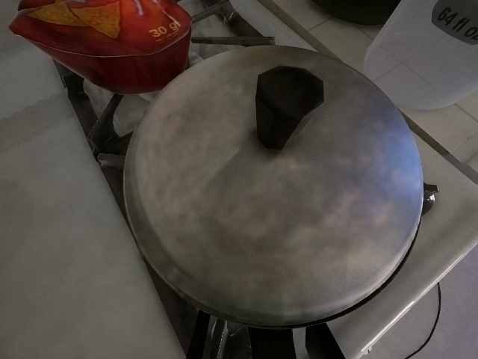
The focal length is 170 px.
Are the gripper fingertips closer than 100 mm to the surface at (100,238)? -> No.
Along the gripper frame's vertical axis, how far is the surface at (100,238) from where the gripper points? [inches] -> The up/down offset of the surface at (100,238) from the tool axis, in the gripper frame, is 0.7 in up.
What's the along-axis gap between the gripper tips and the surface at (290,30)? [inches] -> The surface at (290,30) lies ahead of the gripper tips, along the gripper axis, by 6.8 in.
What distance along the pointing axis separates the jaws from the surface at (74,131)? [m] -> The gripper's remaining advance to be level with the surface at (74,131) is 0.123 m.
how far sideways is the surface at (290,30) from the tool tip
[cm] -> Lining my fingers up with the surface at (290,30) takes a sideways move of 6.4 cm to the right.
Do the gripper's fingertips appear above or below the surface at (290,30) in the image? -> The gripper's fingertips appear below the surface at (290,30) in the image.
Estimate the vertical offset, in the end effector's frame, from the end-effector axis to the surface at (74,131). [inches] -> In the gripper's frame, the vertical correction needed to align with the surface at (74,131) is 5.2 in up.
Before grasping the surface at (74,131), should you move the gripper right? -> No.
